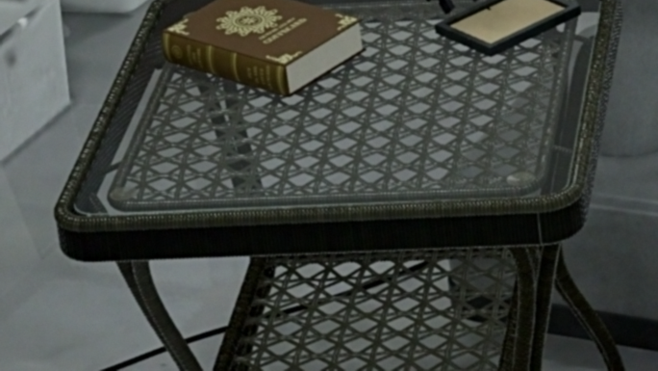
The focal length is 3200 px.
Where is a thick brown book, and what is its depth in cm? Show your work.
Position in the image: (230, 33)
Opposite edges: (181, 19), (345, 63)
Apparent size = √((345 − 181)² + (63 − 19)²) = 170 px
Physical size ≈ 23.1 cm
Distance = focal length × physical size ÷ apparent size = 3200 × 23.1 ÷ 170 = 434.8 cm
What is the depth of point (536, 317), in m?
3.887
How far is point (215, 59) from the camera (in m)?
4.088
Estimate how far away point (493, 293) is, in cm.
420.4
